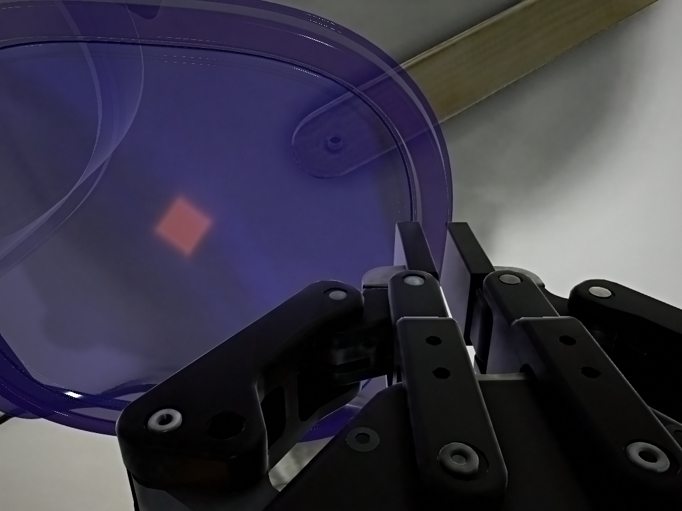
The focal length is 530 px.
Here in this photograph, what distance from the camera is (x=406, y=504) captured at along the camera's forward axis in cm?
7.2

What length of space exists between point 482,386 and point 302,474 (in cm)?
3.6

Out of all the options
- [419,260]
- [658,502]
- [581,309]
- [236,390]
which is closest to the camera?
[658,502]

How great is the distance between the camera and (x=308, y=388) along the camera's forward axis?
124mm

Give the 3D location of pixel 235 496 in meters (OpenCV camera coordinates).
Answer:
(-0.016, 0.036, 0.081)

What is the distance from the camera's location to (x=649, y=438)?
7.4 cm

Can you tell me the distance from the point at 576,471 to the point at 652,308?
0.052 meters

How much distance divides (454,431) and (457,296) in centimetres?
7.4

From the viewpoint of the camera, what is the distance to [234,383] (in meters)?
0.091

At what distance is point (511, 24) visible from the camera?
0.643ft

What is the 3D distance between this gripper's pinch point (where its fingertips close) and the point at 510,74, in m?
0.085

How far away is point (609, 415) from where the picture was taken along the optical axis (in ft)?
0.257

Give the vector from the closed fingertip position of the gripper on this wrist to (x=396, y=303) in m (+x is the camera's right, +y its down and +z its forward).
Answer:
(-0.016, 0.012, -0.055)

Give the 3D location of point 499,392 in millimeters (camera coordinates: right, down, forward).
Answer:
(28, 24, 93)

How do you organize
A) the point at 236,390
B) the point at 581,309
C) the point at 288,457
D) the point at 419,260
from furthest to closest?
the point at 288,457
the point at 419,260
the point at 581,309
the point at 236,390

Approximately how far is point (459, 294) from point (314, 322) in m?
0.052

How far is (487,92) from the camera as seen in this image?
20.9 centimetres

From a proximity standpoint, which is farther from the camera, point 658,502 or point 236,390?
point 236,390

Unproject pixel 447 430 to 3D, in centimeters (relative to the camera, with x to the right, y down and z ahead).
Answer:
(1.5, 2.5, 7.6)

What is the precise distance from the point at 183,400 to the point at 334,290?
45mm

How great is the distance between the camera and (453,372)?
0.087m

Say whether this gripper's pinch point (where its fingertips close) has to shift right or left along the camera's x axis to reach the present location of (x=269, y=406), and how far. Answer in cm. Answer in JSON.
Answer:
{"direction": "left", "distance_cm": 4.2}

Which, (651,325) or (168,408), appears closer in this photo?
(168,408)

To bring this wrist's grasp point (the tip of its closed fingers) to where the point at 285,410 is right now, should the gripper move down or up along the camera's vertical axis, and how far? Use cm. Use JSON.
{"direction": "down", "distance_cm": 3.3}

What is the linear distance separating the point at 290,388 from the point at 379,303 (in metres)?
0.031

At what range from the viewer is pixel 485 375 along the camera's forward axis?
0.322 ft

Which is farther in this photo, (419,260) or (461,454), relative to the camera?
(419,260)
